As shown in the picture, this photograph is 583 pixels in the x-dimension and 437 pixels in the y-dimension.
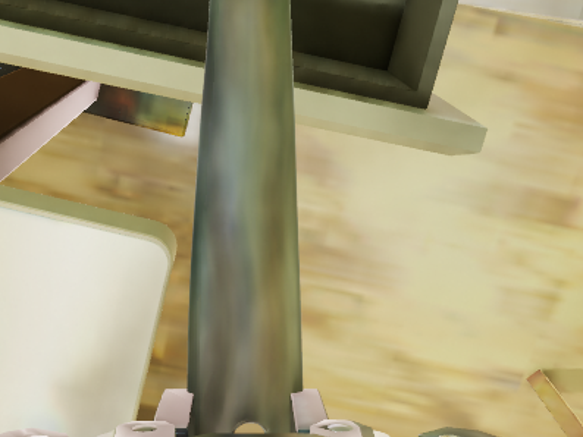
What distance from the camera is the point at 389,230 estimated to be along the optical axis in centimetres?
131.5

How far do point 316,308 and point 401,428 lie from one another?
0.29 metres

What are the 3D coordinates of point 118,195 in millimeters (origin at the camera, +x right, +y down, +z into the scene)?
(-285, -37, 1270)

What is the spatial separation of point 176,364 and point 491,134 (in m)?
0.66

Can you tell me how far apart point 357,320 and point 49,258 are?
1.02m

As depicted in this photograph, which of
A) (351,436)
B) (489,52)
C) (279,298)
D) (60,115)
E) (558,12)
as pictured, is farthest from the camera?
(489,52)

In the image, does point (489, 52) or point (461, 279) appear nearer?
point (489, 52)

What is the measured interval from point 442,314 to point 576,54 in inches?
18.50

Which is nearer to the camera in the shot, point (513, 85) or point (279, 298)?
point (279, 298)

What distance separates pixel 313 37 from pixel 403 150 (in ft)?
2.63

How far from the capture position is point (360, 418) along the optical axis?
1.42 m

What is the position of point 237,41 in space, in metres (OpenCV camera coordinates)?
(-0.013, -0.042, 0.187)

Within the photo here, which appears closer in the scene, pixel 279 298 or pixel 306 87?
pixel 279 298

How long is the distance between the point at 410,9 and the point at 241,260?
329 mm

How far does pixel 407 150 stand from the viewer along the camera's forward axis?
50.22 inches

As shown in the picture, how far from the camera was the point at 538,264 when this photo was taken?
1.35m

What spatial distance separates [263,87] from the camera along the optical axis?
0.19 m

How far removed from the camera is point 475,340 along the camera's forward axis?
1.39m

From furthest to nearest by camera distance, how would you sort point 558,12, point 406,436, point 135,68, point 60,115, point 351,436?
point 406,436
point 60,115
point 558,12
point 135,68
point 351,436

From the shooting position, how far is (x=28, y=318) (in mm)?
390

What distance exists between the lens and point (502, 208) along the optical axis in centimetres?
131.5

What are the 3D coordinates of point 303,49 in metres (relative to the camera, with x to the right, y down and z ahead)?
(0.007, -0.106, 0.493)

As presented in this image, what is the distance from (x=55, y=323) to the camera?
39.1 centimetres
